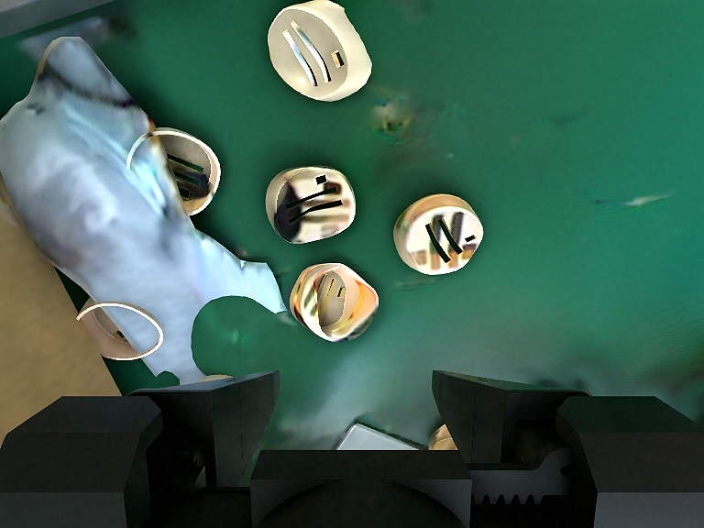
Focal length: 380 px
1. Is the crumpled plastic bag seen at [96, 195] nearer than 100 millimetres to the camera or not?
no
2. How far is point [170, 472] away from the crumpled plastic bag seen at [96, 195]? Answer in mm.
182 millimetres
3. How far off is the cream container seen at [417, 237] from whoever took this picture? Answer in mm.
262 millimetres
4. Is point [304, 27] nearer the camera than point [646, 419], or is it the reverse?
point [646, 419]
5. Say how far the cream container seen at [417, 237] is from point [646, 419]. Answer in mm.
174 millimetres
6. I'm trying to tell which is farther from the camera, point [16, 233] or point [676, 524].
point [16, 233]
